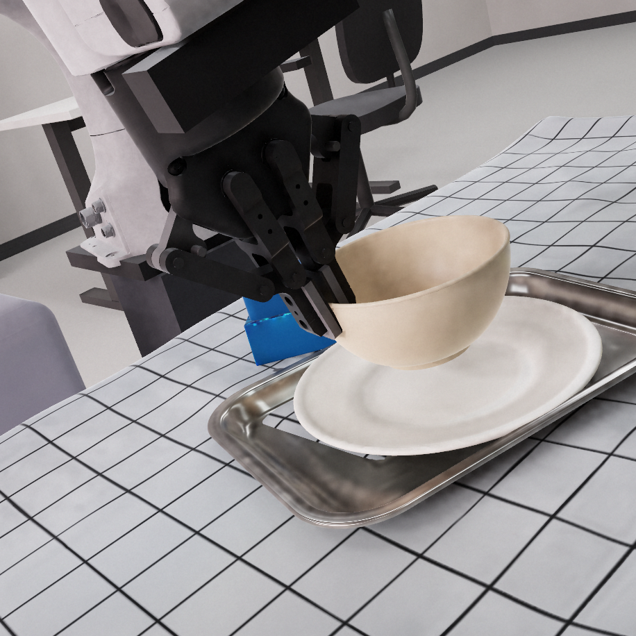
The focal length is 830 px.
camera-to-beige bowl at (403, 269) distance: 516 mm
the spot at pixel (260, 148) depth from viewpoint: 387 mm
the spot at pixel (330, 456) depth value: 459 mm
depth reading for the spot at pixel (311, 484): 439 mm
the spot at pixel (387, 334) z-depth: 420 mm
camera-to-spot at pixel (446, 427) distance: 436 mm
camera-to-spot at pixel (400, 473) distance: 425 mm
